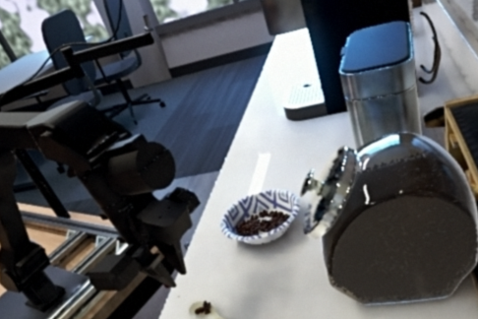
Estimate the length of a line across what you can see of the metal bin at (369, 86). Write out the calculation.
True size ≈ 12.0 cm
Edges: (344, 91), (416, 76)
Apparent size = √((416 - 344)² + (91 - 76)²) = 74 px
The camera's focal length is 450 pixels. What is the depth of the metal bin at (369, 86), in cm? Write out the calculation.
Depth = focal length × true size / apparent size = 450 × 12.0 / 74 = 73.0 cm
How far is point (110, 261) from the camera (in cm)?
57.6
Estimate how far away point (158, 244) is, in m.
0.67
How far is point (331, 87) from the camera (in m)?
1.12
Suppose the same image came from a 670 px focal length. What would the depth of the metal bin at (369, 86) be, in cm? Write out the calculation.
Depth = focal length × true size / apparent size = 670 × 12.0 / 74 = 108.6 cm
